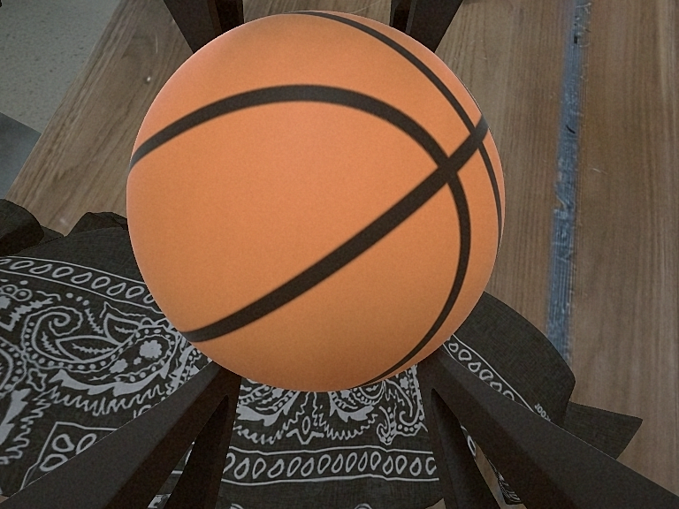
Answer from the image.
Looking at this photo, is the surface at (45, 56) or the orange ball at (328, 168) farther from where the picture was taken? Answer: the surface at (45, 56)
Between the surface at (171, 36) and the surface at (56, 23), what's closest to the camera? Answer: the surface at (171, 36)
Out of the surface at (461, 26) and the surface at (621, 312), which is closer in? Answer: the surface at (621, 312)
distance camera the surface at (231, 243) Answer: 6.0 centimeters
